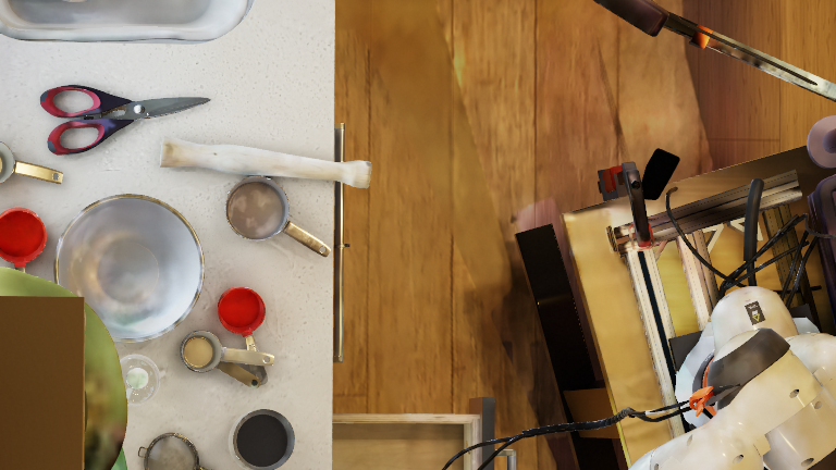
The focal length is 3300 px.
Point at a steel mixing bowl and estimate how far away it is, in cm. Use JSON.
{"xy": [138, 255], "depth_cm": 441.8}
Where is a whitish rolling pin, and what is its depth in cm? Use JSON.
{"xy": [232, 156], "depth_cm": 440.1}
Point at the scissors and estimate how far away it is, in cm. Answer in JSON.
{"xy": [132, 108], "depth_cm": 442.2}
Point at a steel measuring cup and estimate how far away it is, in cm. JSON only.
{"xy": [268, 213], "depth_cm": 443.8}
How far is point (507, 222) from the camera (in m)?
5.395
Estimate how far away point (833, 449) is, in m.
3.908
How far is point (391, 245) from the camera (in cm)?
537.4
